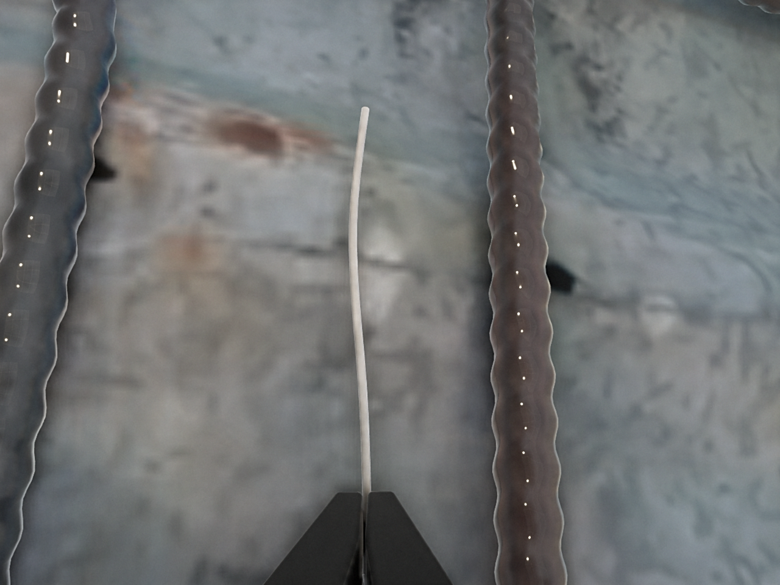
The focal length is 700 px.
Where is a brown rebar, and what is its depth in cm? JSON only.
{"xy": [524, 420], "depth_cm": 12.1}
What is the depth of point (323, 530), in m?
0.10
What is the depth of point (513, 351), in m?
0.13
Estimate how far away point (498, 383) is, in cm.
12.7
